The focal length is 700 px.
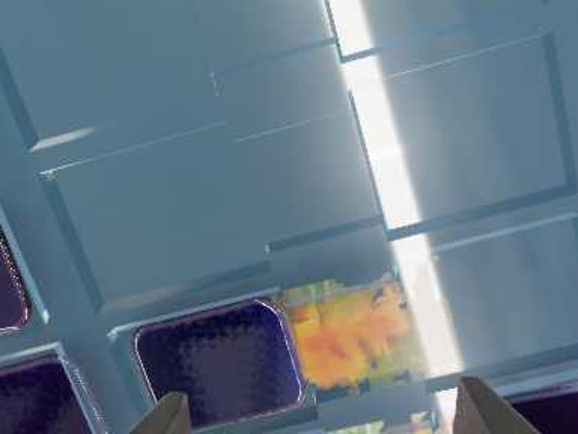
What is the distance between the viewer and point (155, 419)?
3.89 inches

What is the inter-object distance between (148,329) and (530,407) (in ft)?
0.33

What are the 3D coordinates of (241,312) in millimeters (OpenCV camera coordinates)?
(-12, 24, 174)

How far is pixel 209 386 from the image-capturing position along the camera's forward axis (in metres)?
0.18

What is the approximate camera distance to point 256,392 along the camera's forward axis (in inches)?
7.14

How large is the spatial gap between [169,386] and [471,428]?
0.337 ft

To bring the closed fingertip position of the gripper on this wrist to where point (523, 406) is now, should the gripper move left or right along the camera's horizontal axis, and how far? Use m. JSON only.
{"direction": "right", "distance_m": 0.055}

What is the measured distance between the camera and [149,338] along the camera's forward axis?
0.18 metres

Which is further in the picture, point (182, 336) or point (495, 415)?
point (182, 336)

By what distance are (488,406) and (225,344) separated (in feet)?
0.31

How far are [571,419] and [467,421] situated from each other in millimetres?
97

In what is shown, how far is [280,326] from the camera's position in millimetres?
175

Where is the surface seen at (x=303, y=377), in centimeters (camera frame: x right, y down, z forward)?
(0.4, 4.1, 18.0)

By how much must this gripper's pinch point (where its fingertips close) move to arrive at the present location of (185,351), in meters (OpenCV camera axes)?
(-0.031, 0.003, 0.066)

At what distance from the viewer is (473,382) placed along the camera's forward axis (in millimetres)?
102

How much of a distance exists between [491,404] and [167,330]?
0.10 metres

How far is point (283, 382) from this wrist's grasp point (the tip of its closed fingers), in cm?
7.0

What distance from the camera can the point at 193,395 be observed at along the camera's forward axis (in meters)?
0.18

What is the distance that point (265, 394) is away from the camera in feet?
0.59

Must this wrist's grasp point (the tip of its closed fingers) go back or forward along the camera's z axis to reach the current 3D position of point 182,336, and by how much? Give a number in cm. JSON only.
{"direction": "forward", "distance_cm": 6.5}

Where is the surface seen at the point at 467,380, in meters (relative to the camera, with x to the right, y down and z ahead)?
(0.026, 0.024, 0.103)

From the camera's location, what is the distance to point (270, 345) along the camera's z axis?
177 millimetres

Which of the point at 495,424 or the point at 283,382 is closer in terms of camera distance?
the point at 495,424

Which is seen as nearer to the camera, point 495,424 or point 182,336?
point 495,424

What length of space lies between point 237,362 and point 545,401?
0.08 meters
